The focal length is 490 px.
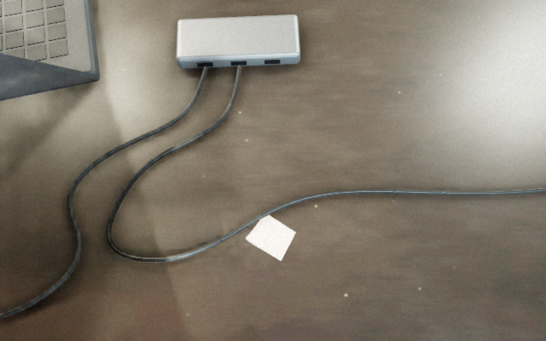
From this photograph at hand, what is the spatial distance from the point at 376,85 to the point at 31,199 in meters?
0.309

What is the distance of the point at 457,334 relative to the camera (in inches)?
14.06

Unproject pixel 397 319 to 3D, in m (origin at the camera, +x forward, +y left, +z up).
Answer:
(0.362, -0.093, -0.111)

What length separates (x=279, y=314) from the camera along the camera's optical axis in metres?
0.365

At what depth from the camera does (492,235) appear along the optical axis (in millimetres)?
382

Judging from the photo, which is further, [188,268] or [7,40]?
[7,40]

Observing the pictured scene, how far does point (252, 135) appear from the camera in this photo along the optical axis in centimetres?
41.7

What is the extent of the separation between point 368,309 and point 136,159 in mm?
224

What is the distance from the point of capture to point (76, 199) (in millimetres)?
400

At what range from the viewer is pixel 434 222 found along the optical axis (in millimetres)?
387

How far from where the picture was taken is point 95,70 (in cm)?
42.7

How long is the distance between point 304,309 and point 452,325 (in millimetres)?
109

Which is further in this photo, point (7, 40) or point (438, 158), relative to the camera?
point (7, 40)

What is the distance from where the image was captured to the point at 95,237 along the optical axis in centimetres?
38.8

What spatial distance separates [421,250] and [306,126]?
139 mm

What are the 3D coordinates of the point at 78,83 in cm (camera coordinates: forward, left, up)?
(43.3, 17.3, 7.7)

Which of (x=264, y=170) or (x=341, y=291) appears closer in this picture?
(x=341, y=291)
